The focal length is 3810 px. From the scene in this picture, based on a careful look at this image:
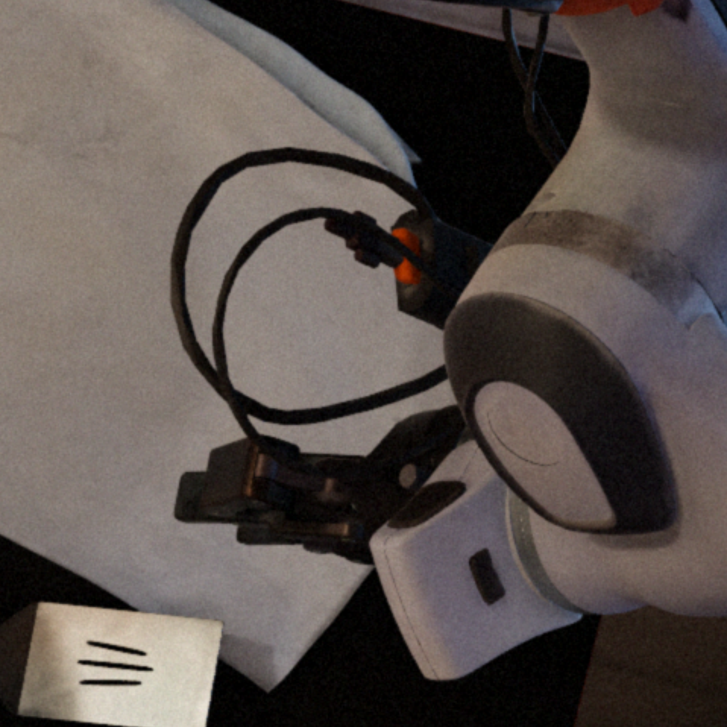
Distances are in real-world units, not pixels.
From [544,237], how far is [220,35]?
447mm

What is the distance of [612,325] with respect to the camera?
135.0 cm

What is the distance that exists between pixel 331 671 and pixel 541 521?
332 mm

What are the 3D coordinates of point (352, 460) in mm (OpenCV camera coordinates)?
(-4, 39, 1539)

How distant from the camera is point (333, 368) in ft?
5.791

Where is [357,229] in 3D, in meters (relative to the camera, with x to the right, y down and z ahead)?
(-0.002, -0.051, 1.467)

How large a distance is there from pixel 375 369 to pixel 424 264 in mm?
298

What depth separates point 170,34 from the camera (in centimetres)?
178.0

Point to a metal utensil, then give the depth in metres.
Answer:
[32, 680], 1.747 metres

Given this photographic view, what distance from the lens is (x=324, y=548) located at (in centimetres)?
161.5

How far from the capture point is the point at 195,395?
1.760 m

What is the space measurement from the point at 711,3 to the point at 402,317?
41.4cm

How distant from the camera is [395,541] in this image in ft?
4.724

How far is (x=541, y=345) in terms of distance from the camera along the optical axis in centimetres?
135.1

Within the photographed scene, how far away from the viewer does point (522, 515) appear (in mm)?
1453
